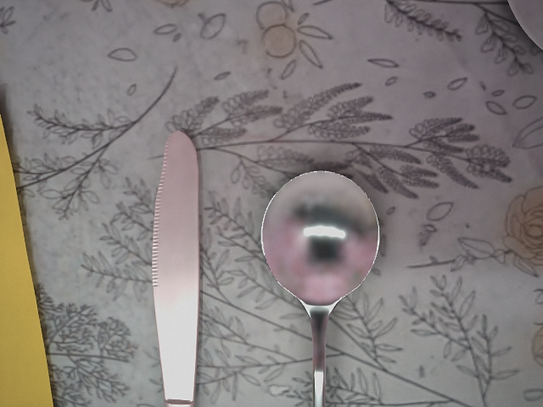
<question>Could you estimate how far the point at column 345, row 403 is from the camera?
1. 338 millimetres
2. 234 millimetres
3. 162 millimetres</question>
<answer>3</answer>
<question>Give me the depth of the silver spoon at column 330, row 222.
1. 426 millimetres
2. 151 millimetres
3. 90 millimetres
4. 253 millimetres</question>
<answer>2</answer>
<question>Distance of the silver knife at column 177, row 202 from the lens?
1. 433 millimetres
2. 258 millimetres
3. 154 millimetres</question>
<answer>3</answer>
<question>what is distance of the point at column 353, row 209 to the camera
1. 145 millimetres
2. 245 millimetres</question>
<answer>1</answer>
